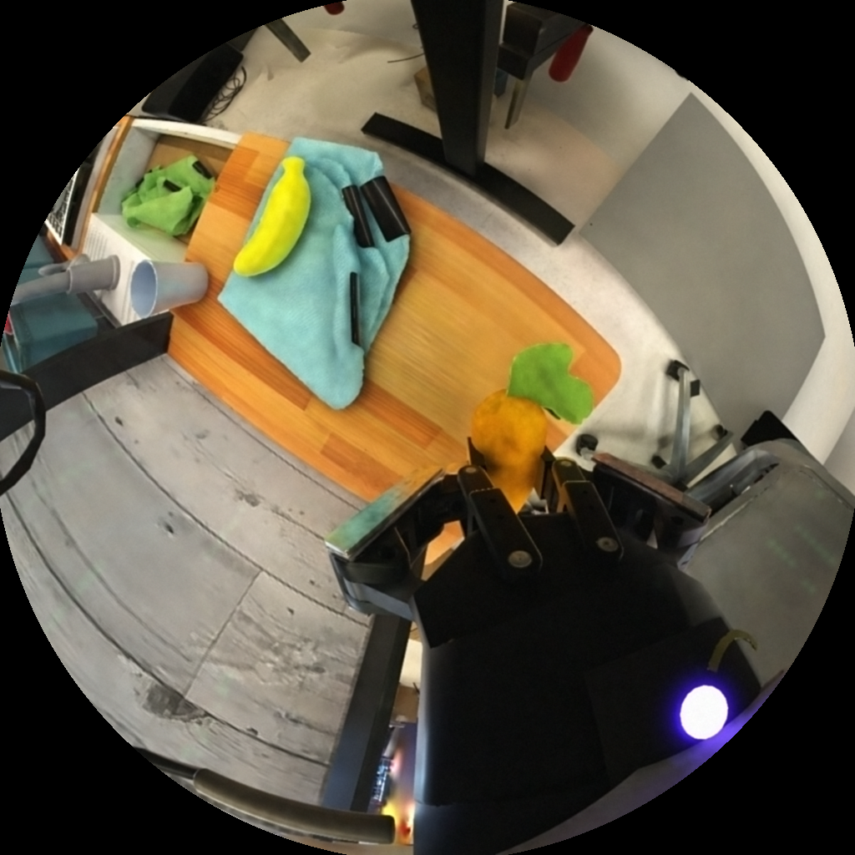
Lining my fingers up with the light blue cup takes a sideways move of 0.248 m to the left.
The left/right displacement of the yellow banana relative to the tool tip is 0.140 m to the left.
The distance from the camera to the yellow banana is 0.146 m.
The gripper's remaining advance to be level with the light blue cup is 0.018 m.
